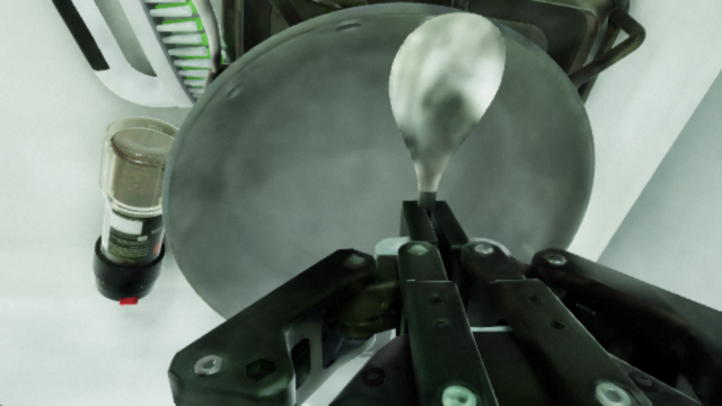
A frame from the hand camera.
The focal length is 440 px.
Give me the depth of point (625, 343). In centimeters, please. 10.7cm.
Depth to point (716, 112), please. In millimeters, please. 303mm.
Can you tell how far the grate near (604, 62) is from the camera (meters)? 0.228m.
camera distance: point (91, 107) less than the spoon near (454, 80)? No.
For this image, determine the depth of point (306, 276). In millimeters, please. 109mm.
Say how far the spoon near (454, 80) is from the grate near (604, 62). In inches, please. 5.3in.
